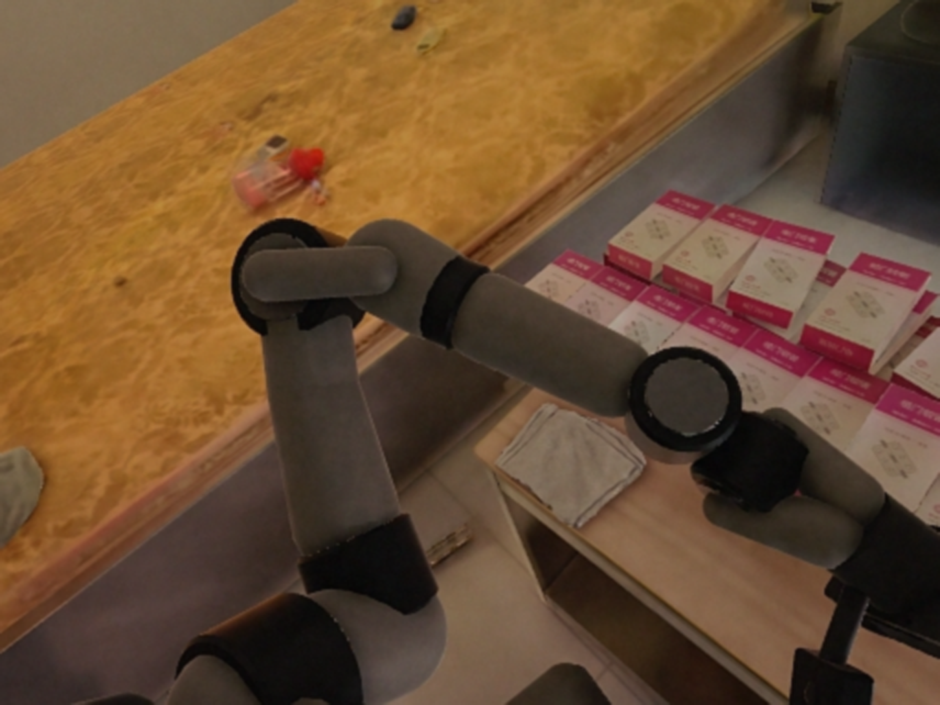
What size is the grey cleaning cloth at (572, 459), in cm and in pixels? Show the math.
Real size ≈ 11.5 cm
Edge pixels: (539, 498), (604, 424)
Apparent size = sqrt((604 - 539)^2 + (498 - 424)^2) = 98 px
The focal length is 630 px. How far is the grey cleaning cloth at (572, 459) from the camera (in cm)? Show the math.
Depth = focal length * real size / apparent size = 630 * 11.5 / 98 = 73.9 cm
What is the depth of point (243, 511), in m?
1.075
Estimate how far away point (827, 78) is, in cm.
163.6
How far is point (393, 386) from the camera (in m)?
1.161
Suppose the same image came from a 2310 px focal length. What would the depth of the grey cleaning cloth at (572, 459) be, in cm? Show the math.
Depth = focal length * real size / apparent size = 2310 * 11.5 / 98 = 271.1 cm
